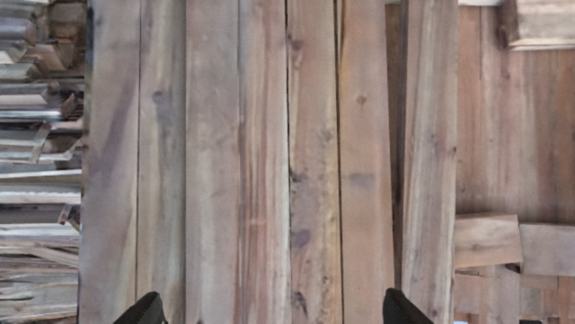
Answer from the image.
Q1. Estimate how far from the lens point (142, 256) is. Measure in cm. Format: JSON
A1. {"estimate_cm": 26.5}

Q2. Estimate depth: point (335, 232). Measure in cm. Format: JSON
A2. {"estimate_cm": 27.1}

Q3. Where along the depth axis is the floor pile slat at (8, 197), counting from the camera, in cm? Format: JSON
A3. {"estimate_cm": 52.3}

